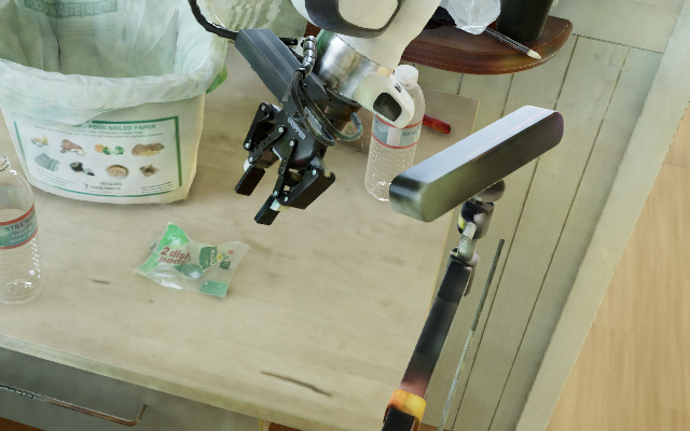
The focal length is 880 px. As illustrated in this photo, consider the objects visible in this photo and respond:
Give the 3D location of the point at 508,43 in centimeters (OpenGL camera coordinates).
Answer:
(22.5, 23.7, -121.9)

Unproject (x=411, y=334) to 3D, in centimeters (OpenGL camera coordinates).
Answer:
(7.7, -13.8, -102.0)

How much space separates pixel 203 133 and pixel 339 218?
0.249m

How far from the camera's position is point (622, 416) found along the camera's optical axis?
2.068 meters

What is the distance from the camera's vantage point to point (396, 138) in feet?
3.614

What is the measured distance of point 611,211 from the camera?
4.859 feet

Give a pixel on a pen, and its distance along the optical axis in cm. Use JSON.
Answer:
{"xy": [524, 49], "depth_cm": 120.7}

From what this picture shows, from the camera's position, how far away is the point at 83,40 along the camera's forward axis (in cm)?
110.5

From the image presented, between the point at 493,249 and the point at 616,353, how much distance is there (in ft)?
2.547

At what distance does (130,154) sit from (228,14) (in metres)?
0.280

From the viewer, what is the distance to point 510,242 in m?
1.593

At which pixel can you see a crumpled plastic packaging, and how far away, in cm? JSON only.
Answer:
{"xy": [181, 265], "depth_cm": 103.9}

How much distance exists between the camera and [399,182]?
62.2 cm

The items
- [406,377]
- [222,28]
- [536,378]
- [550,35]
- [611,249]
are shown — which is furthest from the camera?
[536,378]

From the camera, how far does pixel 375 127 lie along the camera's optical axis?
43.77 inches

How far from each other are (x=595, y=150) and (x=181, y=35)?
0.699 m

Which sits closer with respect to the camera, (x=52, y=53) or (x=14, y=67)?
(x=14, y=67)

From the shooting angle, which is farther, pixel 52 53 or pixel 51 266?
pixel 52 53

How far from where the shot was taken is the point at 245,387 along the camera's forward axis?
94.3 centimetres
